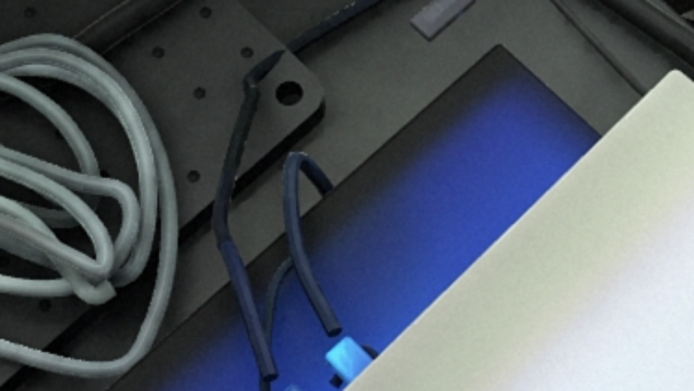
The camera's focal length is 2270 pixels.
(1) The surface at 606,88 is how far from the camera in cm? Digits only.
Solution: 90.8
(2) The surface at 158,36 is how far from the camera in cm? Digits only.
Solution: 92.1
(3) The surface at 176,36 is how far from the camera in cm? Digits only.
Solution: 92.0
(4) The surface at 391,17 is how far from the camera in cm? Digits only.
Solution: 92.9
